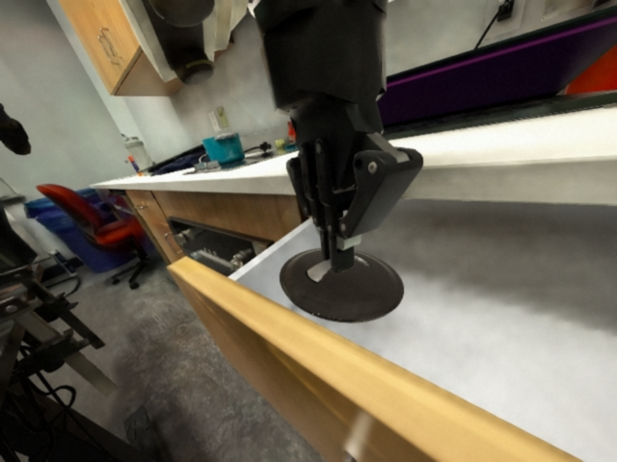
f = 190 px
Prompt: Compare the teal pot at column 218, row 146 with the grey shaker bottle at column 136, row 153: which one is closer to the camera?
Response: teal pot

Prompt: Is the spot at column 352, row 254 nearer the camera than the spot at column 335, row 150 is?
Response: Nope

Prompt: Estimate how far from the lens the spot at column 26, row 447 is. In cm, please. Just the number.
Response: 35.3

